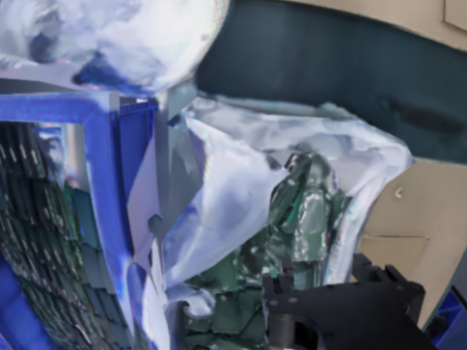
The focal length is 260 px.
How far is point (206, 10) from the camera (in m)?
0.20
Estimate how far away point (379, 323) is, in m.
0.09
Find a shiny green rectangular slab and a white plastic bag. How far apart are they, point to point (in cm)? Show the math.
Shiny green rectangular slab: pixel (309, 232), depth: about 25.2 cm
White plastic bag: pixel (240, 181), depth: about 20.4 cm
Offset across the image: about 8.6 cm
Depth offset = 25.2 - 20.4 = 4.8 cm
Straight-line distance = sqrt(offset across the image^2 + depth offset^2) = sqrt(8.6^2 + 4.8^2) = 9.8 cm
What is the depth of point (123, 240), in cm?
17.0
